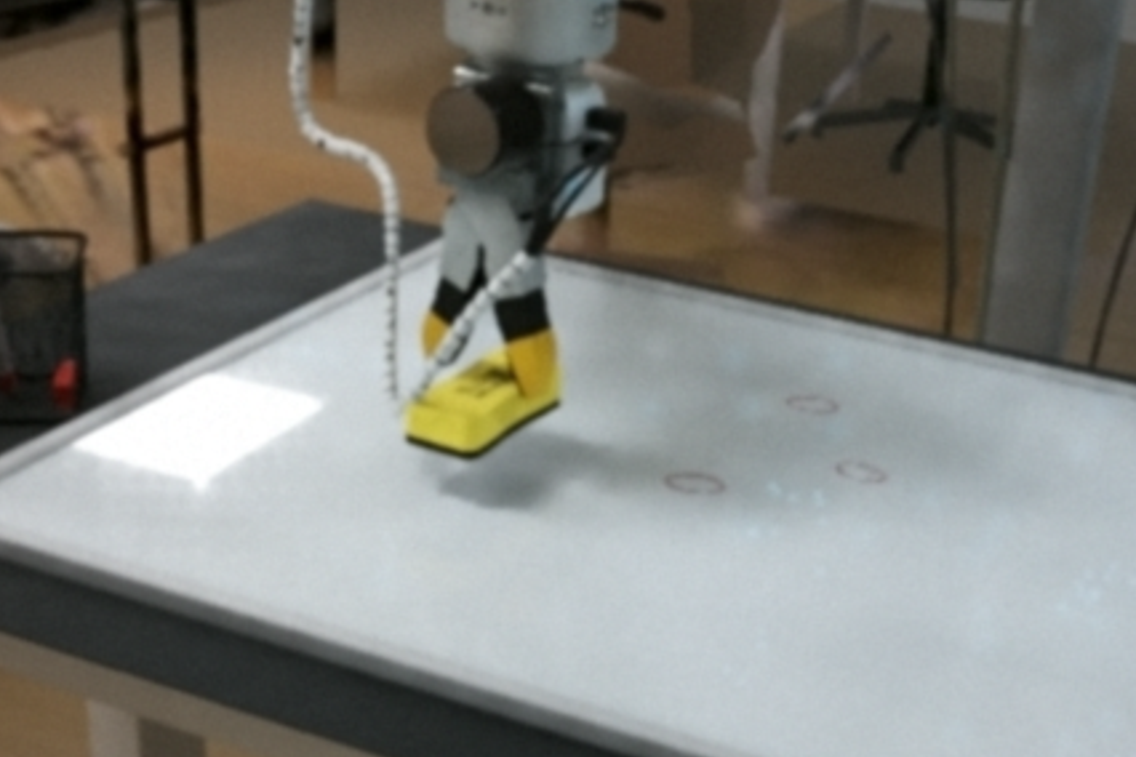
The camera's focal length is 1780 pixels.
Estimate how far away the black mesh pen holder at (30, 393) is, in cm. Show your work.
Real size ≈ 13.1 cm
Edges: (10, 229), (13, 426)
Size in the image = sqrt((13 - 10)^2 + (426 - 229)^2) = 197 px
Distance = focal length * real size / size in the image = 1780 * 13.1 / 197 = 118.4 cm
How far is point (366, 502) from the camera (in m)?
1.06
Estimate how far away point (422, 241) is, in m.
1.53
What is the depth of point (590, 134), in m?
1.05
